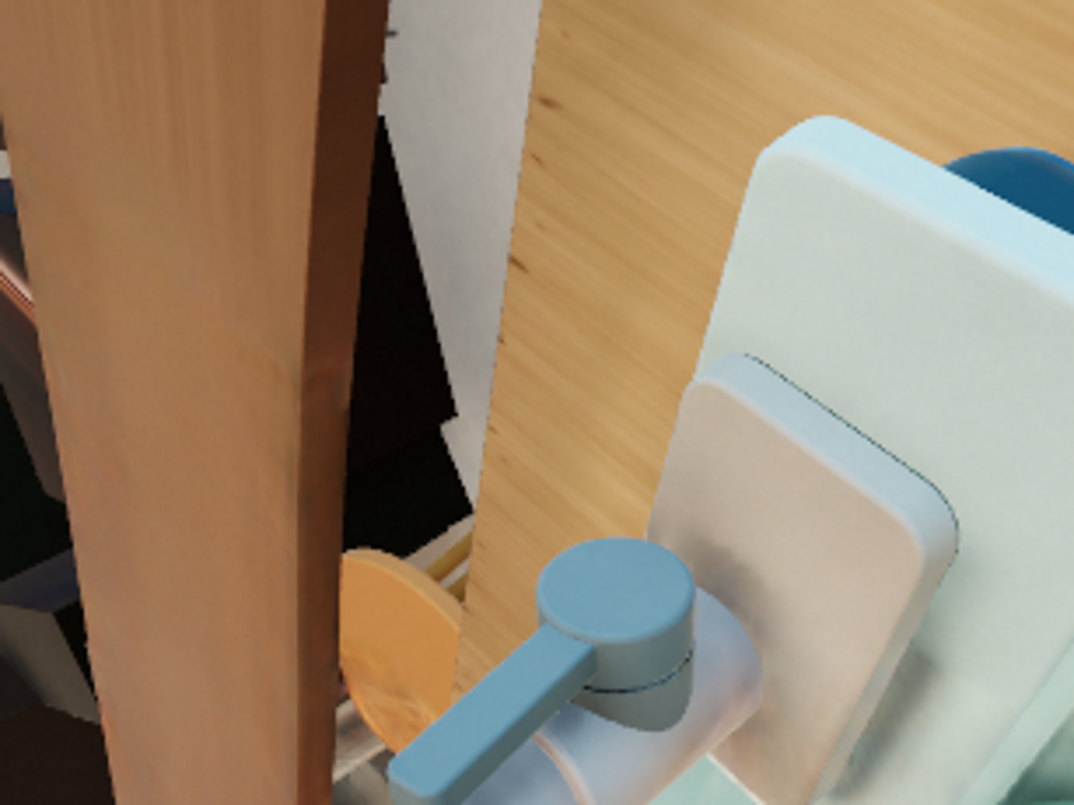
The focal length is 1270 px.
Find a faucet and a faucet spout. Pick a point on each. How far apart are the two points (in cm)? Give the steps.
Faucet: pixel (876, 554), depth ≈ 18.9 cm
Faucet spout: pixel (561, 785), depth ≈ 19.3 cm
Offset across the image ≈ 5.9 cm
Depth offset = 19.3 - 18.9 = 0.4 cm
Total distance = sqrt(offset across the image^2 + depth offset^2) = sqrt(5.9^2 + 0.4^2) = 5.9 cm
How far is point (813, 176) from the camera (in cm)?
18.0
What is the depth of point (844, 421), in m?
0.194
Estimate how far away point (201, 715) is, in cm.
44.7
